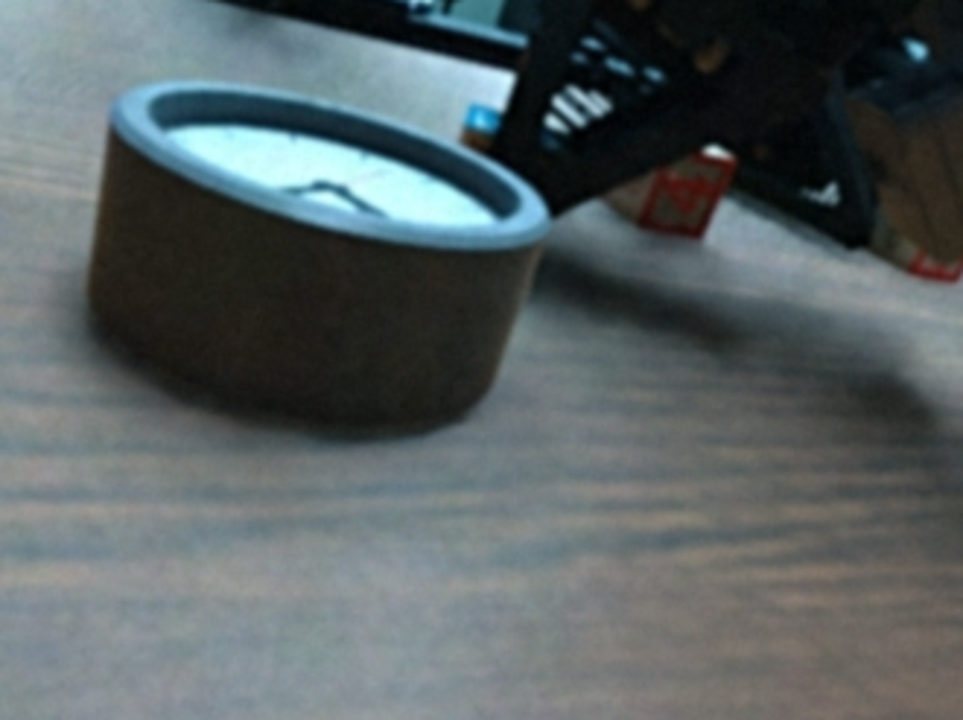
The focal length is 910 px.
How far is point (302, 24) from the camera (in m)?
0.55
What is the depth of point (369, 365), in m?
0.13
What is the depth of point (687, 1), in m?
0.19
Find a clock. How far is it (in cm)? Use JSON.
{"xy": [278, 313], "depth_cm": 12.8}
